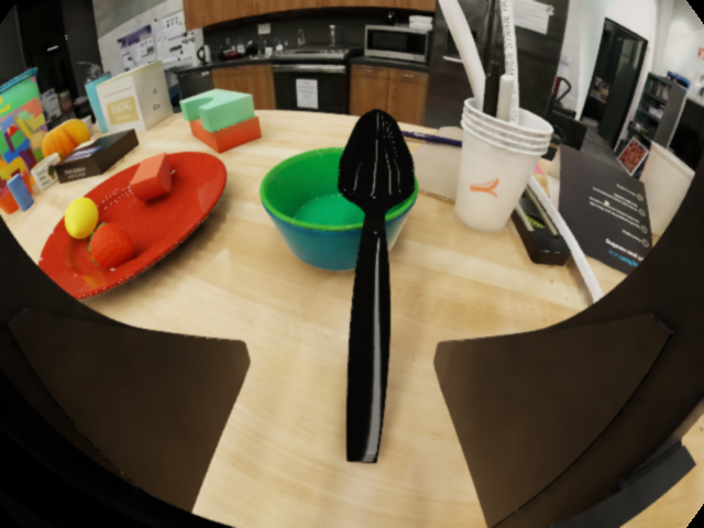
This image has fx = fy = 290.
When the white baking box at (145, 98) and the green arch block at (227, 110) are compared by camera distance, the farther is the white baking box.
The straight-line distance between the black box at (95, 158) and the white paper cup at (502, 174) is 599 mm.
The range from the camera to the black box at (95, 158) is 351 mm.
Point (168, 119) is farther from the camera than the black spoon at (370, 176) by 361 mm.
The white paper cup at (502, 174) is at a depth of 208 mm.
